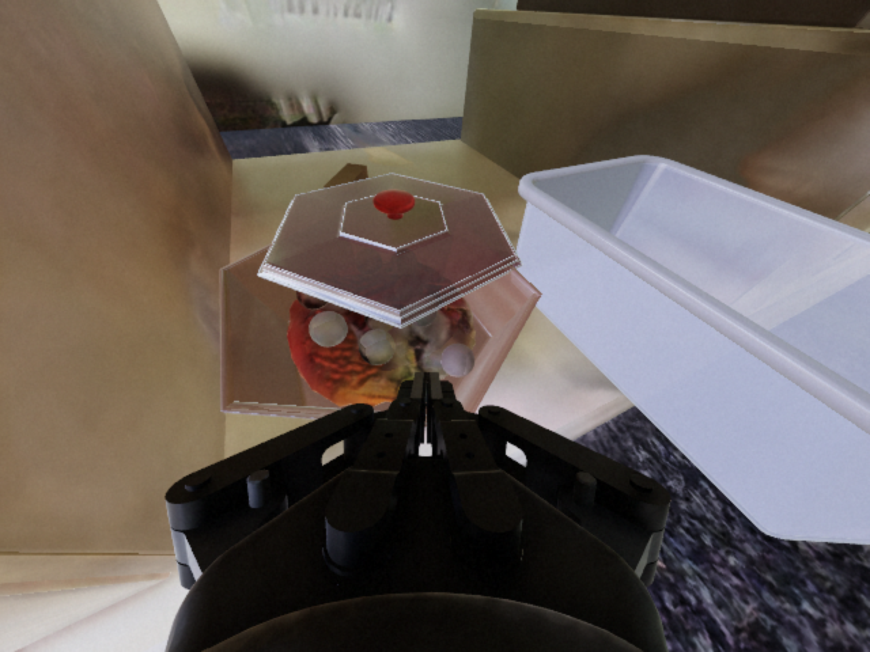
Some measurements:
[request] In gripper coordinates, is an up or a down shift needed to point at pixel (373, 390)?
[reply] Down
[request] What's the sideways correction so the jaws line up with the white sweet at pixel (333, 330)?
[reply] Left by 6.5 centimeters
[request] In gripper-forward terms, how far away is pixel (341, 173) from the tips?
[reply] ~35.4 centimeters
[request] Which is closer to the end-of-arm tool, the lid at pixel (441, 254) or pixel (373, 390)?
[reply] Pixel (373, 390)
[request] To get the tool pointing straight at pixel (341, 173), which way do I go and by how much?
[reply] Left by 14.4 centimeters / up by 23.5 centimeters
